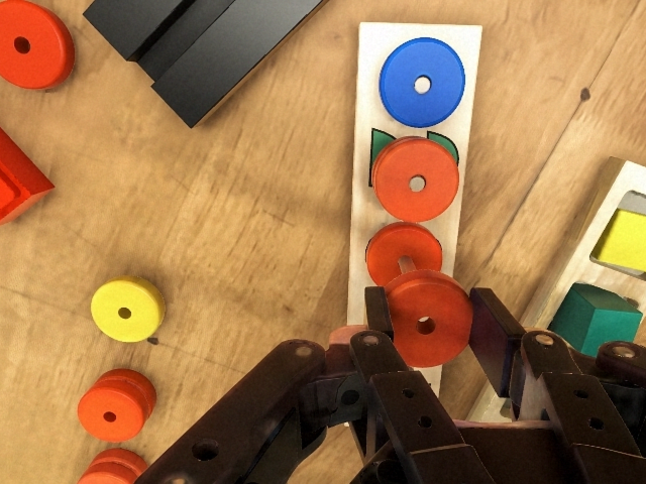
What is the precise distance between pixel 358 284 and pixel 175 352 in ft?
0.382

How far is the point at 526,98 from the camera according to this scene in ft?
0.707

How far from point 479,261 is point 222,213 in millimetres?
139

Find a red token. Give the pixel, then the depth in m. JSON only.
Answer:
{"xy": [123, 413], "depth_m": 0.255}

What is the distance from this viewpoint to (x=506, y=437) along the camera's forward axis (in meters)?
0.090

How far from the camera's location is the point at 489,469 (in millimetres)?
82

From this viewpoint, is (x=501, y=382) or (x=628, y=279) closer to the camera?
(x=501, y=382)

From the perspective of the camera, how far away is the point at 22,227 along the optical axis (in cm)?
24.4

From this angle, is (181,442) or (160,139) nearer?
(181,442)

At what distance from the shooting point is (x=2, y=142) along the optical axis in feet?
0.726

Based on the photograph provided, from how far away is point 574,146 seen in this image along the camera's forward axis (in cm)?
22.2

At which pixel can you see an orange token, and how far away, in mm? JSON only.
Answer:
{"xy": [394, 200], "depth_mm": 199}

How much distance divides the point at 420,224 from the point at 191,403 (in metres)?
0.175

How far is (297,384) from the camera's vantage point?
0.107 meters

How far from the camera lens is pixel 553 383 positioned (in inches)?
3.82

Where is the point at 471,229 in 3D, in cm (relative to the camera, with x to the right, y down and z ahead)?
(7.9, -0.7, 23.7)

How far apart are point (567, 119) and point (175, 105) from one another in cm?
18.6

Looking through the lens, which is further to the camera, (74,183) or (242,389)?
(74,183)

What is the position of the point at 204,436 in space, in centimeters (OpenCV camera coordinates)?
(-2.3, 3.7, 8.8)

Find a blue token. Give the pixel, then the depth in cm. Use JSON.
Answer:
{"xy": [398, 94], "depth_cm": 19.5}
